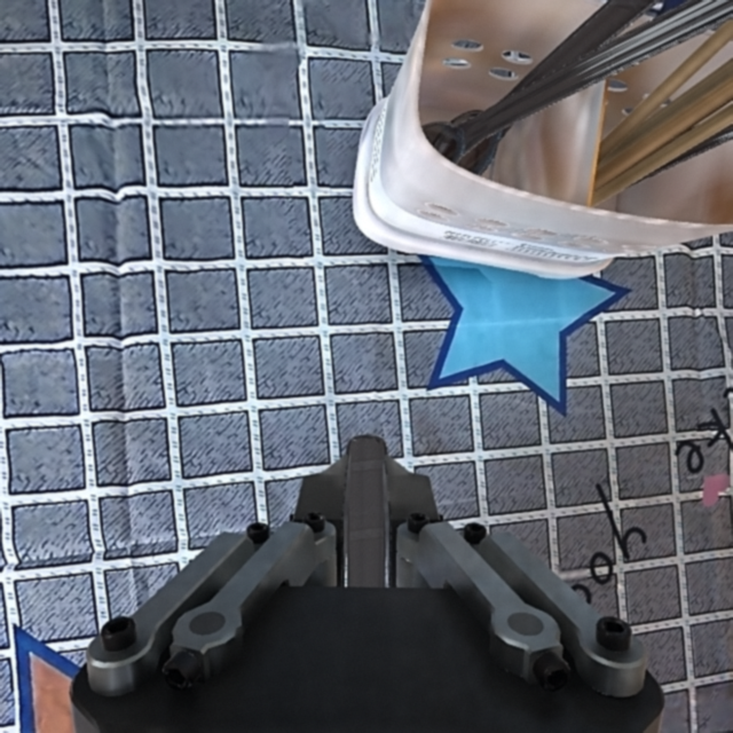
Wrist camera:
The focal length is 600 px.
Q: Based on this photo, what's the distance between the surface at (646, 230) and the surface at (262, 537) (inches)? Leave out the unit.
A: 8.4
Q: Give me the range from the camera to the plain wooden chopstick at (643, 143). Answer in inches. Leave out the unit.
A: 10.8
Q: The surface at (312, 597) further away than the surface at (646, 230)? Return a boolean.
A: false
